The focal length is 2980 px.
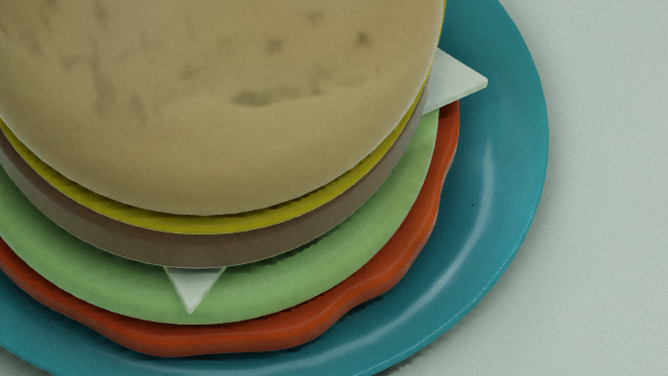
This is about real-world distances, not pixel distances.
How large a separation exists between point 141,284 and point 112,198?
0.070ft

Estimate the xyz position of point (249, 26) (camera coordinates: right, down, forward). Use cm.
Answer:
(-1.1, -2.2, 39.7)

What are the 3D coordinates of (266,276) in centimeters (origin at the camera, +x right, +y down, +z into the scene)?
(-1.0, 1.3, 42.3)

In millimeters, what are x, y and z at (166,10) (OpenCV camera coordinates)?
(-22, -24, 397)

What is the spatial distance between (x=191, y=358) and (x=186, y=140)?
1.99 inches

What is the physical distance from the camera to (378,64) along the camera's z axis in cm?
40.2

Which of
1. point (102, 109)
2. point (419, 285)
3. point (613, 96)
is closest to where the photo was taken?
point (102, 109)

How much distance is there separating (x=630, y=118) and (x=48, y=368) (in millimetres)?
102

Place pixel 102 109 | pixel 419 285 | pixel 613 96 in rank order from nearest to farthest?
pixel 102 109 → pixel 419 285 → pixel 613 96

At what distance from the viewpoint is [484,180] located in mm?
452

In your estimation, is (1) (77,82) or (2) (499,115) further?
(2) (499,115)

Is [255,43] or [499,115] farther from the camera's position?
[499,115]

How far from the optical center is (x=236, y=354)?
436 mm

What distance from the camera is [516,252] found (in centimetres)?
44.4

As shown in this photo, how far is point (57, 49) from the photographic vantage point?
0.398 metres

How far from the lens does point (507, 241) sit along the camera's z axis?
0.445 metres

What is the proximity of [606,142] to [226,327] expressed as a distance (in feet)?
0.244

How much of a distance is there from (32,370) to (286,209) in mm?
60

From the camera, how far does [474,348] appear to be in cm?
44.8

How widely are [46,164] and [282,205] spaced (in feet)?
0.108

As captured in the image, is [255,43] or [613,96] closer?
[255,43]

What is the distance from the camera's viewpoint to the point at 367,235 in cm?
42.7

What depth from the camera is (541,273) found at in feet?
1.490
